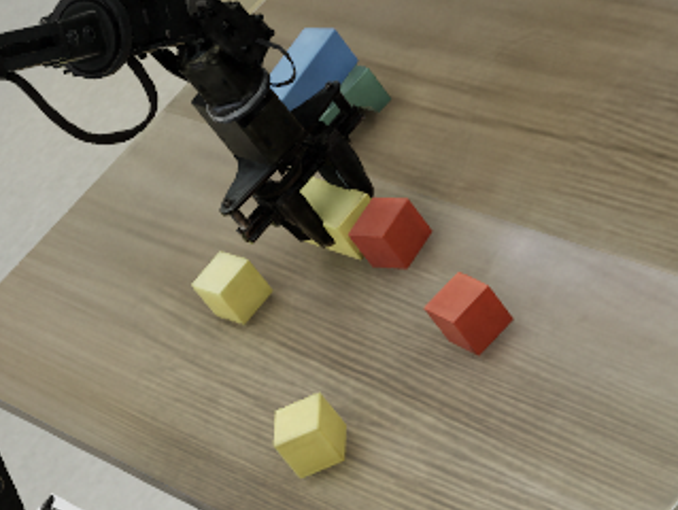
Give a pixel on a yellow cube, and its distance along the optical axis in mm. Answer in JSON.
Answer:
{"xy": [232, 283], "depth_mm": 1823}

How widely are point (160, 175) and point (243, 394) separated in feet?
0.859

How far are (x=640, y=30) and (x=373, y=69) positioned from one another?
20.1 centimetres

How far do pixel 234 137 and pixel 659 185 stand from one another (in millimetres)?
247

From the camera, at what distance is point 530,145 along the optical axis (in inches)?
70.99

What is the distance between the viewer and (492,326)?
5.543 feet

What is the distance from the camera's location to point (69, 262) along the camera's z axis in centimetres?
199.3

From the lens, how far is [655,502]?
1532 millimetres

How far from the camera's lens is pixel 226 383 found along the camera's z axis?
70.98 inches

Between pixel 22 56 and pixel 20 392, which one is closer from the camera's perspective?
pixel 22 56

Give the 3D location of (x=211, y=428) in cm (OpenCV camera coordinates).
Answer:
(-7.2, 9.8, 178.0)

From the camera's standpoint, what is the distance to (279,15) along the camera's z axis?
6.773ft

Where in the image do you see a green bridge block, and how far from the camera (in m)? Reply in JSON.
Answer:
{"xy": [366, 83], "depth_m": 1.905}

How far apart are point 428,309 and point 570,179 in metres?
0.124

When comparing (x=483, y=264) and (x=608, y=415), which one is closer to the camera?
(x=608, y=415)

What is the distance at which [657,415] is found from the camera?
5.174ft

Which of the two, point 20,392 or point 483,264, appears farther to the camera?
point 20,392

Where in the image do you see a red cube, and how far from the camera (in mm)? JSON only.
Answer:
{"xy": [385, 234], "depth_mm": 1770}

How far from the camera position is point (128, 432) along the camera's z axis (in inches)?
71.75

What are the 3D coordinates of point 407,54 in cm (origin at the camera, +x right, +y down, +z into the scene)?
(4.2, -12.3, 194.5)
